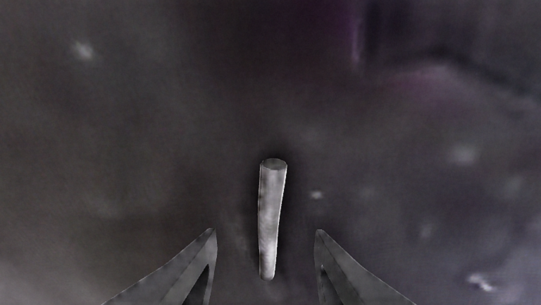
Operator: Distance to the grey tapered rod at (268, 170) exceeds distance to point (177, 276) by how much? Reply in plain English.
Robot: That's about 0.033 meters.
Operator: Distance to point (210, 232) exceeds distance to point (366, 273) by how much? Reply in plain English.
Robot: That's about 0.030 meters.
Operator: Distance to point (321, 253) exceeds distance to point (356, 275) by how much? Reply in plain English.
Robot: That's about 0.026 meters.
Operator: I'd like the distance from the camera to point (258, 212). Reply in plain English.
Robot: Roughly 0.116 meters.
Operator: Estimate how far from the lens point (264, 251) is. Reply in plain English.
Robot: I'd estimate 0.125 meters.
